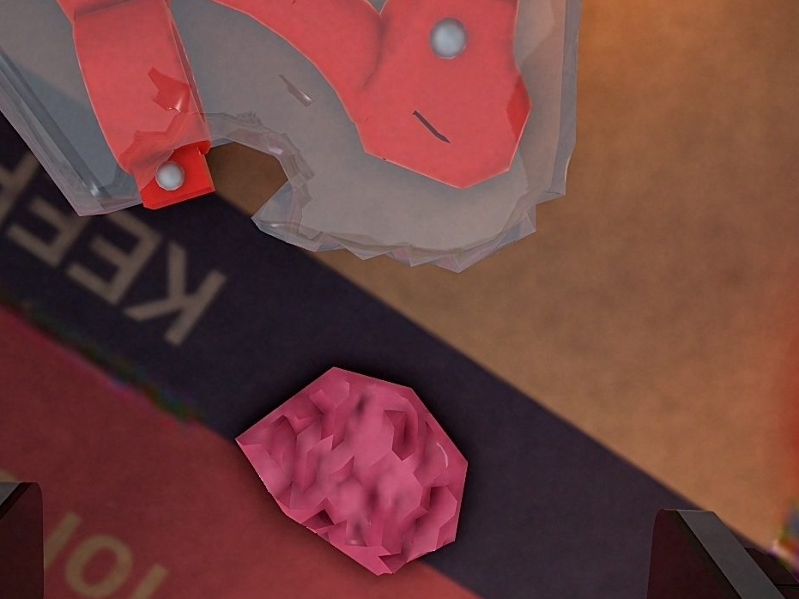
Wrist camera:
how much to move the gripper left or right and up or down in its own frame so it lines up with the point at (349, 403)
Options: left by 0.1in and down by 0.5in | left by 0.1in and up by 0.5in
left by 0.1in and down by 0.5in

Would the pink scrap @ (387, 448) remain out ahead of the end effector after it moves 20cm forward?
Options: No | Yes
No

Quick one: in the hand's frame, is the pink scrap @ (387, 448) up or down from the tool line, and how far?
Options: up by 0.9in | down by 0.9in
down by 0.9in

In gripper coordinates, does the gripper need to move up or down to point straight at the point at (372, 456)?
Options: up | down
down

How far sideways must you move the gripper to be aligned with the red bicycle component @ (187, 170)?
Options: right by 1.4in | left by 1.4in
left by 1.4in

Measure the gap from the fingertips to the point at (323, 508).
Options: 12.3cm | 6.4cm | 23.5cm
12.3cm

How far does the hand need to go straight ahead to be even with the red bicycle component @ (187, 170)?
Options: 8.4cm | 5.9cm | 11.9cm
8.4cm

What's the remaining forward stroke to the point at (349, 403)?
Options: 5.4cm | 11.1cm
11.1cm

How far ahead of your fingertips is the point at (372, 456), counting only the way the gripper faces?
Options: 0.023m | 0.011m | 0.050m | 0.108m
0.108m

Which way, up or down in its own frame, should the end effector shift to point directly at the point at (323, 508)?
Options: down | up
down

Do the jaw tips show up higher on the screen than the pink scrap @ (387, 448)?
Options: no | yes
no

